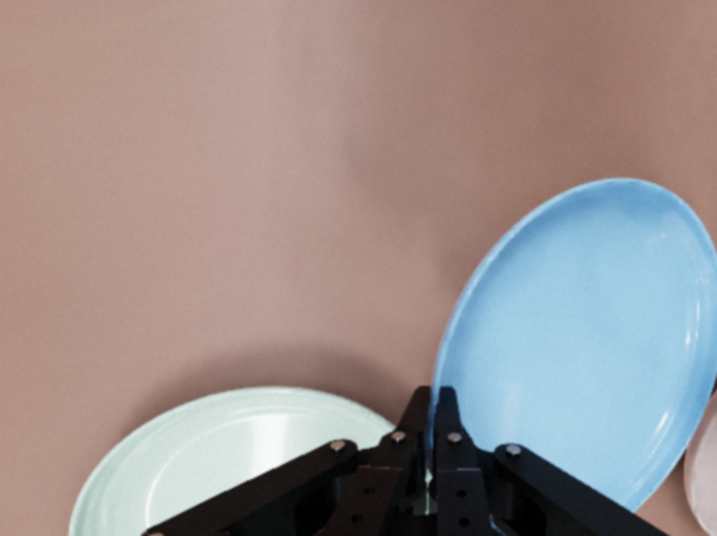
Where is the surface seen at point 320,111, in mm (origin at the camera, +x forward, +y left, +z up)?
(213, 11, 75)

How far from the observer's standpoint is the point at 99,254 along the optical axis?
0.733 ft

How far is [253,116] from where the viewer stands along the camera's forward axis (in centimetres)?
21.4

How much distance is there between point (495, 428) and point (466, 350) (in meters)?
0.050

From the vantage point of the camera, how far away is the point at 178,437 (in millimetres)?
227

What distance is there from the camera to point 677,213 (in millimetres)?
164

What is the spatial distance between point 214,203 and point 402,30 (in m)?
0.129

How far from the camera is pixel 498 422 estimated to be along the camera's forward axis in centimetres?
16.9

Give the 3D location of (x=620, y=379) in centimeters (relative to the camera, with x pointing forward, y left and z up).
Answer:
(18.5, -16.4, -6.8)

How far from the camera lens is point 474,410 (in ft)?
0.543

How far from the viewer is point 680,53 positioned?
0.201m

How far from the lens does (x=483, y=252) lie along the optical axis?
217mm

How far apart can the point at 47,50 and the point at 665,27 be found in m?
0.310

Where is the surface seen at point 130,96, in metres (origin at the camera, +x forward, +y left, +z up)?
(0.215, 0.095, 0.073)

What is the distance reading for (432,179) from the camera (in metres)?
0.214

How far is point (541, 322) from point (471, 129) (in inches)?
4.51

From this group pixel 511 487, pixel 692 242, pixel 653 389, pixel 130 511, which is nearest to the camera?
pixel 511 487

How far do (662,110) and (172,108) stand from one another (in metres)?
0.270

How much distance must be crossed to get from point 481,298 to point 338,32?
0.486ft

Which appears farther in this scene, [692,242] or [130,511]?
[130,511]

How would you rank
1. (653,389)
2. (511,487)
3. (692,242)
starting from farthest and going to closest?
(653,389) → (692,242) → (511,487)

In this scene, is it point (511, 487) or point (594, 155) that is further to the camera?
point (594, 155)
